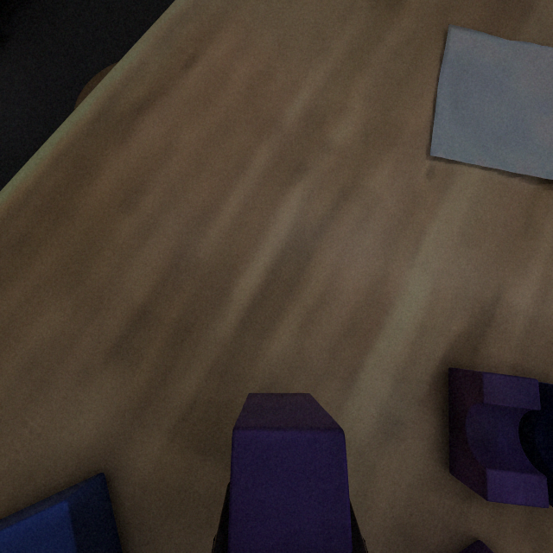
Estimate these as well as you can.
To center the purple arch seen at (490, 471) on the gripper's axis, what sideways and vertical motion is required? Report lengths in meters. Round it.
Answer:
Shift 0.13m right and 0.04m down.
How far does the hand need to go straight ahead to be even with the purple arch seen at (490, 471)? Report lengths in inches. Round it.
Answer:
I'd say 2in.
